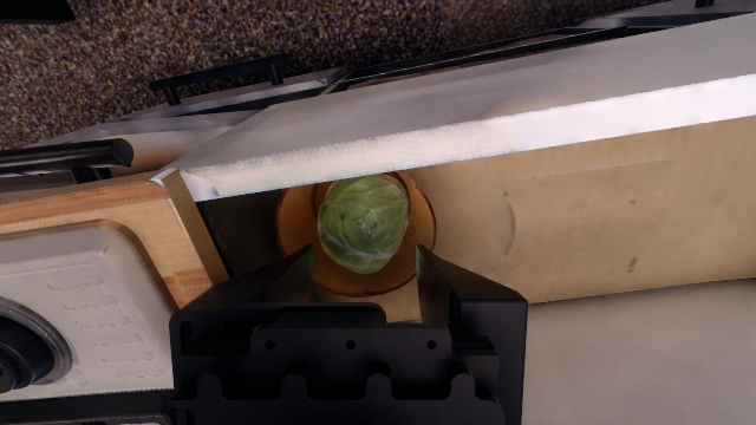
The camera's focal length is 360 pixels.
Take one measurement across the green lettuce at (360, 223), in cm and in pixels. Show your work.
Real size: about 5.1 cm
Edges: (318, 223), (407, 223)
Apparent size = 407 - 318 = 89 px
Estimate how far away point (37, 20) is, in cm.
53.8
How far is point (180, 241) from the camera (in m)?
0.133
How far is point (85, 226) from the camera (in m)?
0.127
